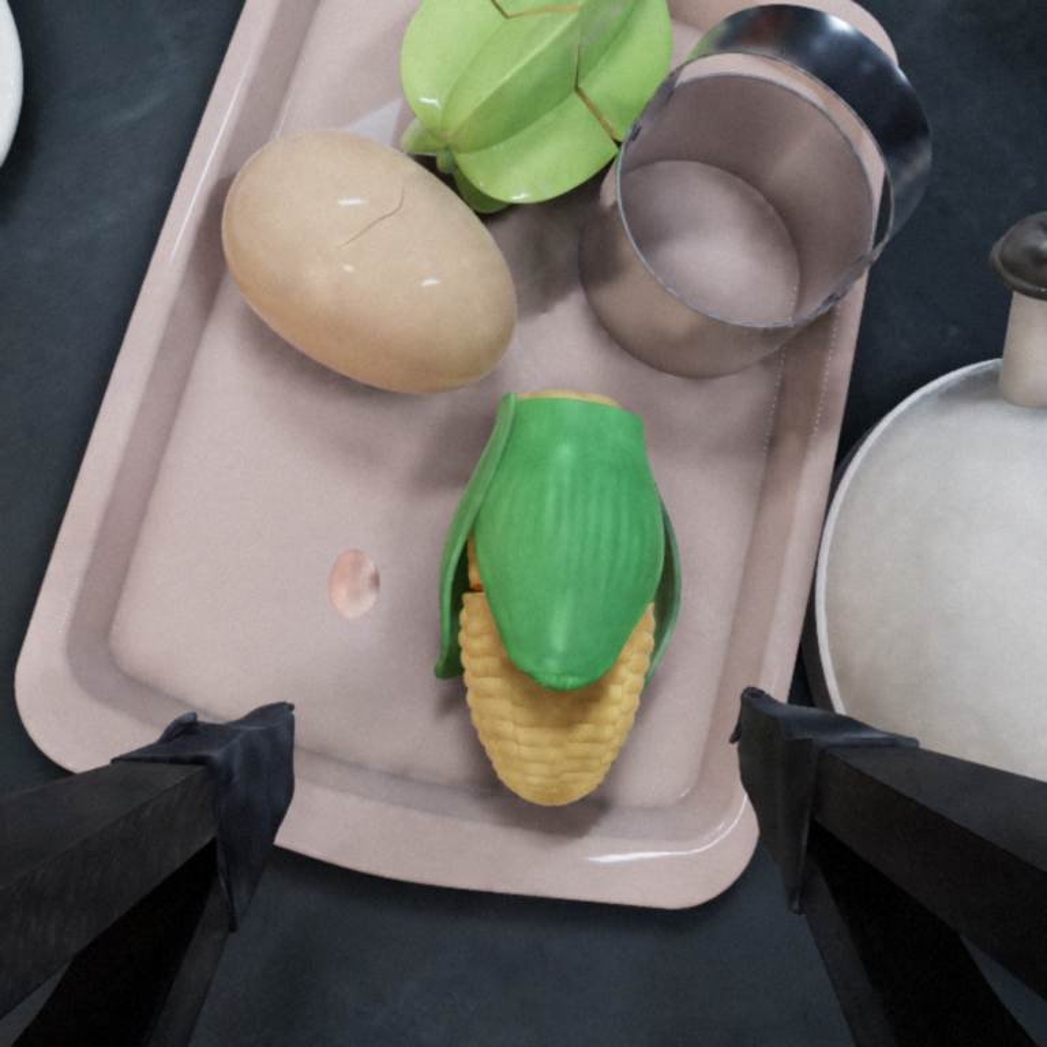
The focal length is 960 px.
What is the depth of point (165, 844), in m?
0.10
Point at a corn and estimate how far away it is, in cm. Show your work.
Pixel: (580, 536)
Opposite edges: (489, 758), (627, 411)
Apparent size = √((627 - 489)² + (758 - 411)²) = 373 px
Actual size ≈ 6.9 cm
Depth = focal length × actual size / apparent size = 960 × 6.9 / 373 = 17.8 cm
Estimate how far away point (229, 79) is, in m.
0.20
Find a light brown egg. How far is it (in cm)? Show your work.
Pixel: (400, 312)
Opposite edges: (236, 175), (505, 355)
Apparent size = √((505 - 236)² + (355 - 175)²) = 324 px
Actual size ≈ 5.8 cm
Depth = focal length × actual size / apparent size = 960 × 5.8 / 324 = 17.2 cm
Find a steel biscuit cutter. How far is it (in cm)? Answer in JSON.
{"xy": [766, 111], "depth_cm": 20.8}
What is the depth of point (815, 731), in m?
0.12
